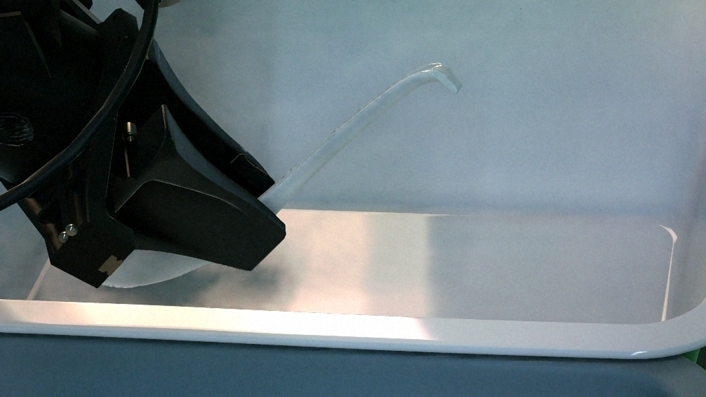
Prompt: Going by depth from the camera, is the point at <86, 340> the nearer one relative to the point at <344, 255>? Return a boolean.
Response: True

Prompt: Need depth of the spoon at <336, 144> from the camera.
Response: 32.8in

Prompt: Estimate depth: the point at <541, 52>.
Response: 34.8in

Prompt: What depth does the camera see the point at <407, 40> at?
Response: 35.1in

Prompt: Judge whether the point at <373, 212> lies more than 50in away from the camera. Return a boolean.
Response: False

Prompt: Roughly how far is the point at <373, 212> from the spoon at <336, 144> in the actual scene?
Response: 3.5in

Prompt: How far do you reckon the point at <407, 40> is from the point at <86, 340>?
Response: 8.6in

